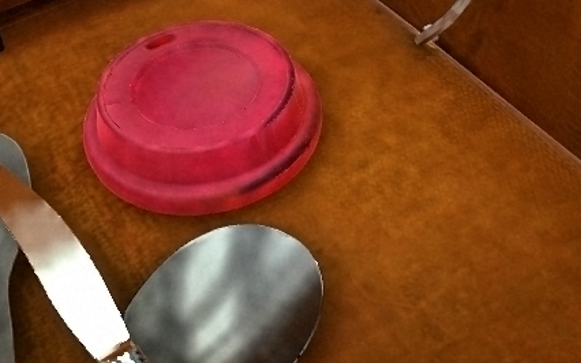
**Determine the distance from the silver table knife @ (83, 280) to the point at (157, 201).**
0.047 m

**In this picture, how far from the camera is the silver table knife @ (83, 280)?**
0.347 m

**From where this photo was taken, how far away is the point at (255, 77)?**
0.402 m

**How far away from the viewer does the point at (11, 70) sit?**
0.459 m

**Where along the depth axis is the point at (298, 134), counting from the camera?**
0.395 m

